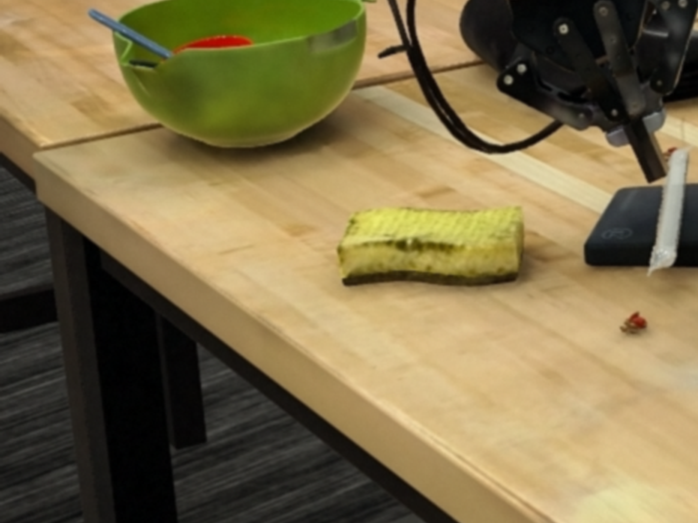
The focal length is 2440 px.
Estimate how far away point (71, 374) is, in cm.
194.6
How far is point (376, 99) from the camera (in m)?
1.912
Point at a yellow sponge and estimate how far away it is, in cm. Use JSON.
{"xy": [467, 248], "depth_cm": 148.8}
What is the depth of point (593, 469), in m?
1.234
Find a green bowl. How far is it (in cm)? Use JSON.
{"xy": [264, 90], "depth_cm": 173.9}
